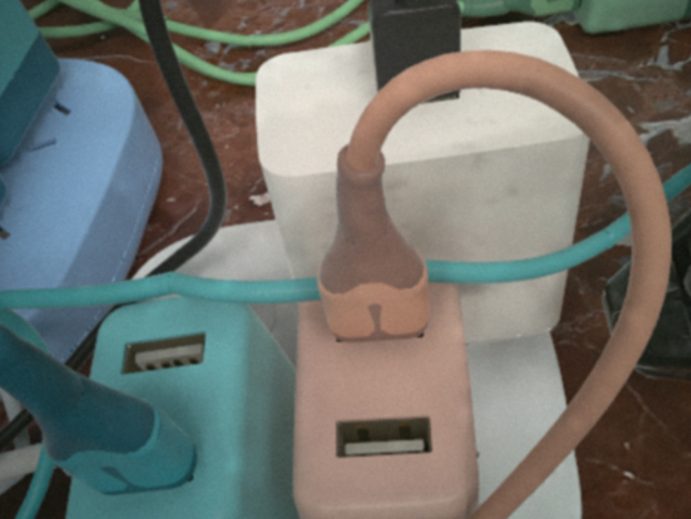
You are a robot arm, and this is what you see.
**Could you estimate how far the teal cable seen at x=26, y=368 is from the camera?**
8.5 cm.

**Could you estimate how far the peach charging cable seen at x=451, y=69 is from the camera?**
7.4 cm.

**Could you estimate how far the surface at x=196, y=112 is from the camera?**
13.4 cm.

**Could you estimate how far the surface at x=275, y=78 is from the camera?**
14.1 cm.

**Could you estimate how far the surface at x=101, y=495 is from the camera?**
11.5 cm.

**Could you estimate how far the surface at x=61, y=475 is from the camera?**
20.1 cm.

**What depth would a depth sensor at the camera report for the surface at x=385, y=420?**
11.4 cm.

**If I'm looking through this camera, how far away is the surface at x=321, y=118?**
13.3 cm.

